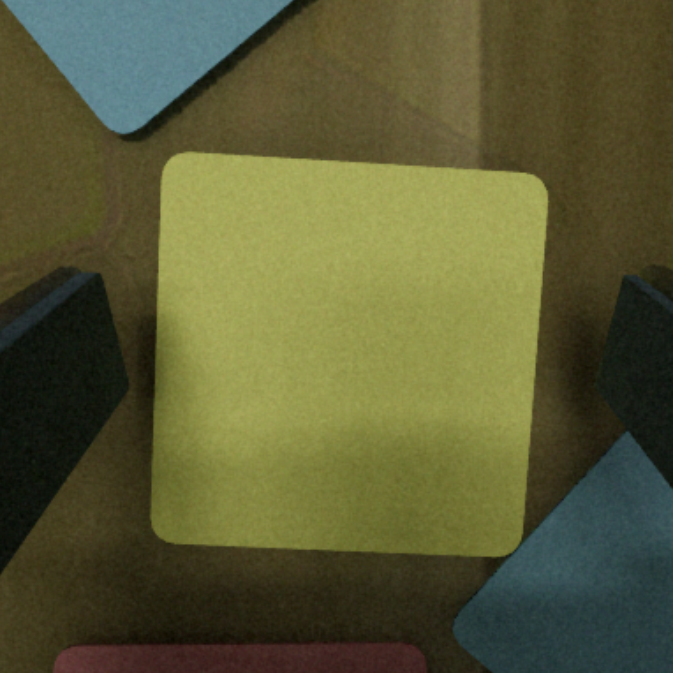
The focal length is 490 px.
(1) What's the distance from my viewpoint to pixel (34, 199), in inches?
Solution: 3.8
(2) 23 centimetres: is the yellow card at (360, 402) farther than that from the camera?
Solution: no
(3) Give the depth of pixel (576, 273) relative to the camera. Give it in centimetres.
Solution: 9.9
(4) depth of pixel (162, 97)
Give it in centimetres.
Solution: 9.3
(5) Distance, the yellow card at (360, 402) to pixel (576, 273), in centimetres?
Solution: 5.1
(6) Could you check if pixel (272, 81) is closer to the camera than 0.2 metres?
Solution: yes
